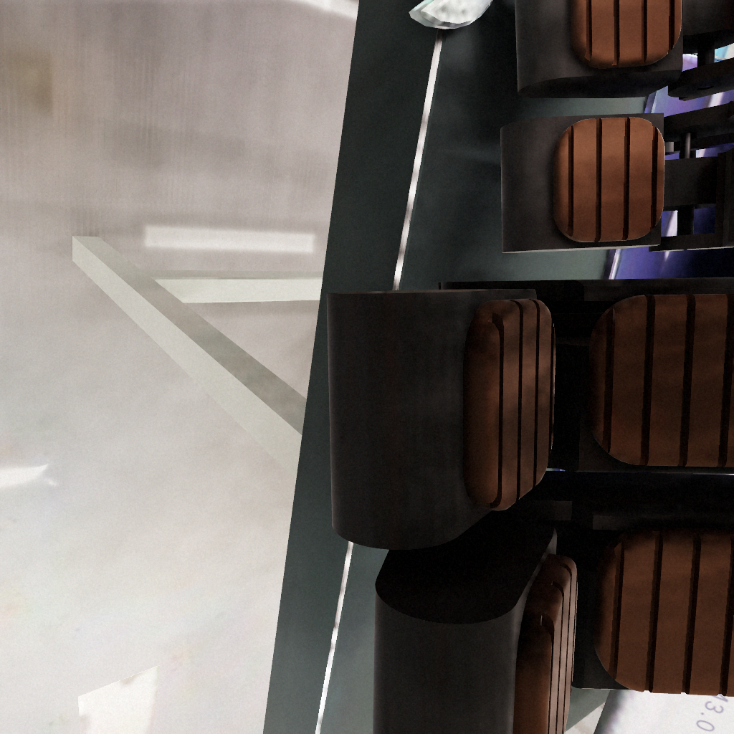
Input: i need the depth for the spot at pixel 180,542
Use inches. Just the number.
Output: 39.9
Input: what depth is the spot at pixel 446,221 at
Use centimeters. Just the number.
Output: 11.4
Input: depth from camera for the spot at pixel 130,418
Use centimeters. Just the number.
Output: 87.5
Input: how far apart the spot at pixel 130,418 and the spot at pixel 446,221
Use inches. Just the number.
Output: 33.2
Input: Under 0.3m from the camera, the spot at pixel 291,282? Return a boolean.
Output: false
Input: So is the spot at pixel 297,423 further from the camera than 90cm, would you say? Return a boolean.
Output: false
